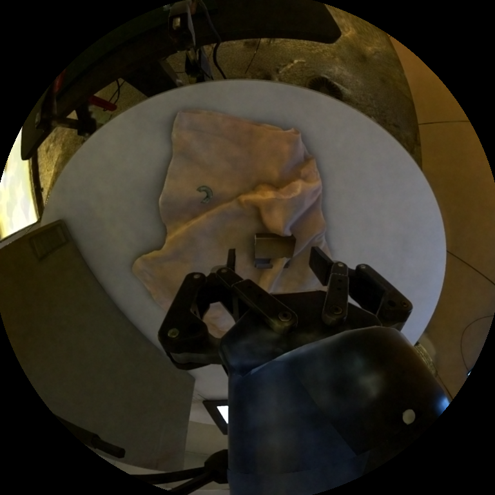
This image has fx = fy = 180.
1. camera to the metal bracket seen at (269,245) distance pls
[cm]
18.3
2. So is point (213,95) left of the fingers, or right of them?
left
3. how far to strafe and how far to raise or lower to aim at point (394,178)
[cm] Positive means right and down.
(19.1, -9.3)
